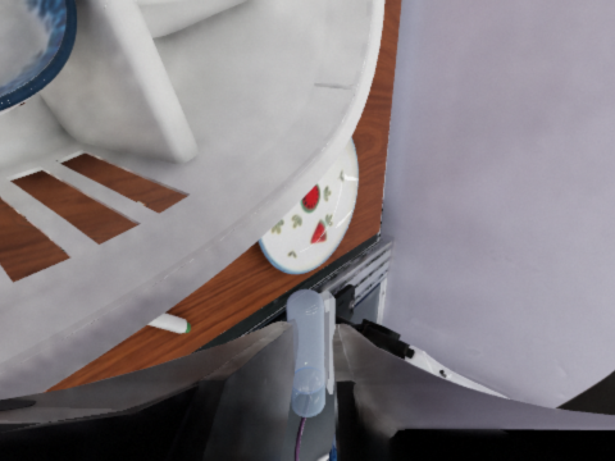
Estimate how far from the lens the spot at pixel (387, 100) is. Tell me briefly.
Around 51 cm.
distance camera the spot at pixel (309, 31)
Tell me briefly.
Somewhere near 16 cm.
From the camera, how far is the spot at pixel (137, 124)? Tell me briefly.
Estimated at 15 cm.
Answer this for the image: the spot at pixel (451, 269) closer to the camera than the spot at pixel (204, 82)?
No.
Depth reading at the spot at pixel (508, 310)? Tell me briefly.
Roughly 56 cm.
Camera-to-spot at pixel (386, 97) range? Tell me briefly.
I'd estimate 51 cm.
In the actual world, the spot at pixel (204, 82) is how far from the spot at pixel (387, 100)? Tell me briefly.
approx 40 cm
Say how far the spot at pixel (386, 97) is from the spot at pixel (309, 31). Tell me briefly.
Just about 39 cm.
